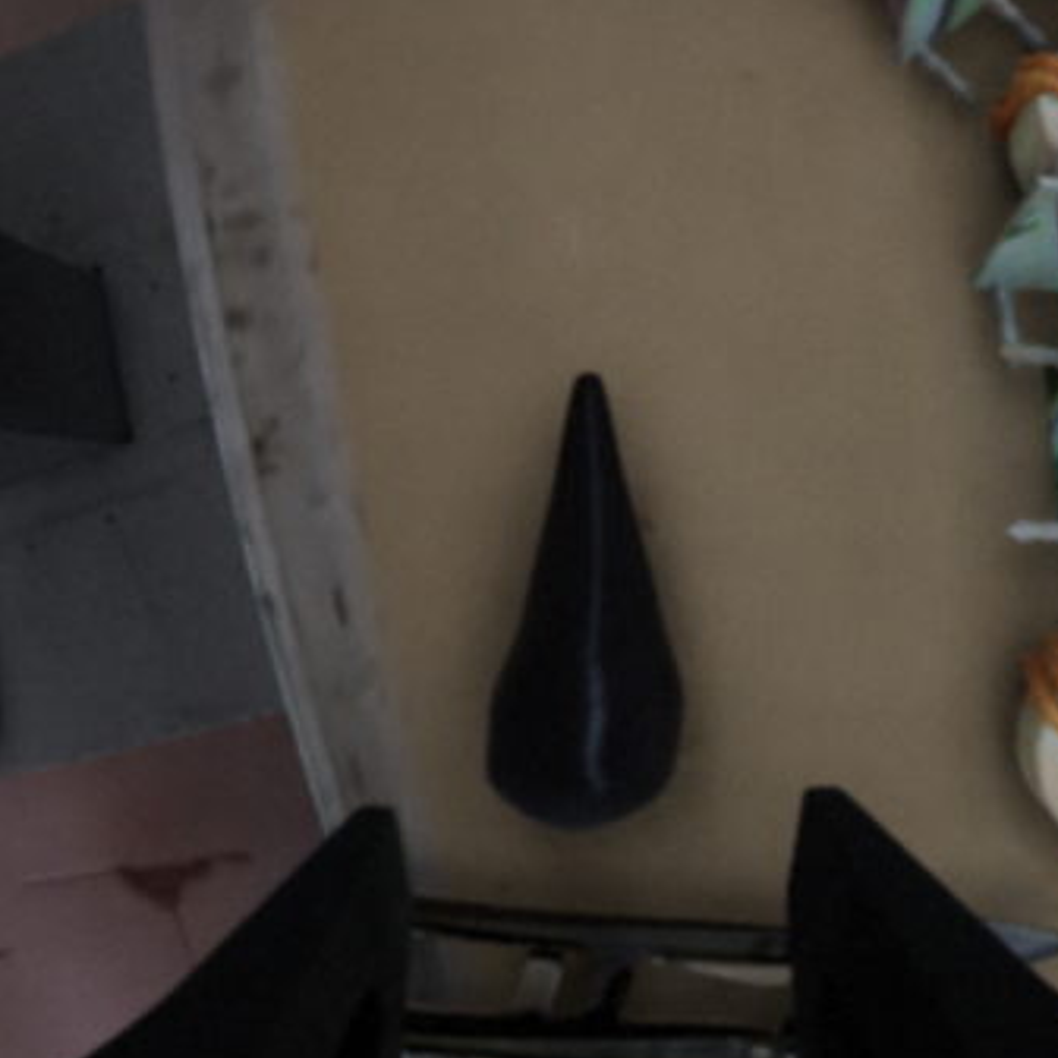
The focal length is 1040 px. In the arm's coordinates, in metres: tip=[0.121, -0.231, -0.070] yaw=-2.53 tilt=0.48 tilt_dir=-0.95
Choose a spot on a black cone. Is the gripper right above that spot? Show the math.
Black cone: at (590, 669)
Going straight down, the gripper lands at: (597, 788)
Error right in the picture ≈ -0.001 m
Error up in the picture ≈ 0.013 m
Picture right, in the arm's axes = (cos(yaw), sin(yaw)) = (cos(-2.53), sin(-2.53)) = (-0.819, -0.574)
Picture up, in the arm's axes = (-sin(yaw), cos(yaw)) = (0.574, -0.819)
Move = error right · picture right + error up · picture up = -0.001 · (-0.819, -0.574) + 0.013 · (0.574, -0.819) = (0.008, -0.010) m
New position = tip + move = (0.121, -0.231) + (0.008, -0.010) = (0.129, -0.241) m
Distance to move = √(0.008² + (-0.010)²) = 0.013 m
Lined up (within 0.02 m)? 0.013 < 0.02, so yes
